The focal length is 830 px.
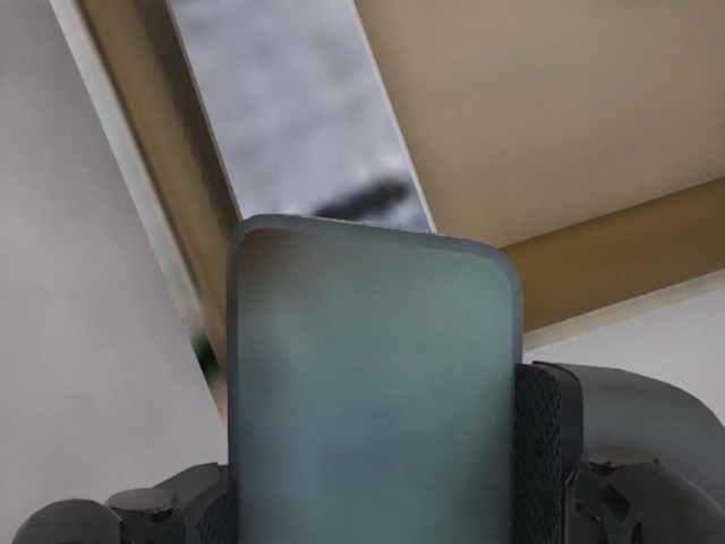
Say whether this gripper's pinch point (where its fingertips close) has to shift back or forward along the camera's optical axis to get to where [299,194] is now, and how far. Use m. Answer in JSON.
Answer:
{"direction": "forward", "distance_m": 0.076}

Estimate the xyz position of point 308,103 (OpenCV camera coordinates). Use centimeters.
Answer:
(-1.4, -4.4, 21.6)

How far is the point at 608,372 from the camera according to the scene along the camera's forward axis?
0.363 feet

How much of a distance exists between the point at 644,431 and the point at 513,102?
157 millimetres

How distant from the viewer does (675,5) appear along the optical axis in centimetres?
23.6

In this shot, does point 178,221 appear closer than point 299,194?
Yes

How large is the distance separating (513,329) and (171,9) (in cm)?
14.1

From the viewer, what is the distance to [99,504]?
7.0 centimetres

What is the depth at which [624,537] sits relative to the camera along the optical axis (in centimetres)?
7.5

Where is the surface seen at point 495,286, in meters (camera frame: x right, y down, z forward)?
(0.019, 0.002, 0.120)

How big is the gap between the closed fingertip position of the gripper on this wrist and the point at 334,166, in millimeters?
102

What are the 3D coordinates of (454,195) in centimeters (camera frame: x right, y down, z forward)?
(2.7, -2.2, 24.1)

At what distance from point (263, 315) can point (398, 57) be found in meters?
0.14

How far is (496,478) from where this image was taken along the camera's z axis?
0.12 metres

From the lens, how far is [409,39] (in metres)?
0.24

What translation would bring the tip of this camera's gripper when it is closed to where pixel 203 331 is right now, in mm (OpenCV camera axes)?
(-37, -27, 41)

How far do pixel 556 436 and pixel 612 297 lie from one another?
8.2cm

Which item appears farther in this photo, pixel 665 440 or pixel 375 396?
pixel 375 396

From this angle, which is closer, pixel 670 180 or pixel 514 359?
pixel 514 359

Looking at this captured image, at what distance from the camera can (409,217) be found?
8.61 inches

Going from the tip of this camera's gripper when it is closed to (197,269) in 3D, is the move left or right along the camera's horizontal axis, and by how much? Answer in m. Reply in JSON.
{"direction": "left", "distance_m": 0.041}

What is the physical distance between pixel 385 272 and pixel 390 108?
0.11m

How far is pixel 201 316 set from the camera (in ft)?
0.60

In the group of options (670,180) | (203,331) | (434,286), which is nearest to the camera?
(434,286)

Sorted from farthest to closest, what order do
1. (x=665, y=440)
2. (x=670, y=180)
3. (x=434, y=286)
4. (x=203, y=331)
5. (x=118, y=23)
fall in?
(x=670, y=180) > (x=118, y=23) > (x=203, y=331) > (x=434, y=286) > (x=665, y=440)

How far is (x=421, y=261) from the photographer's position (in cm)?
11.9
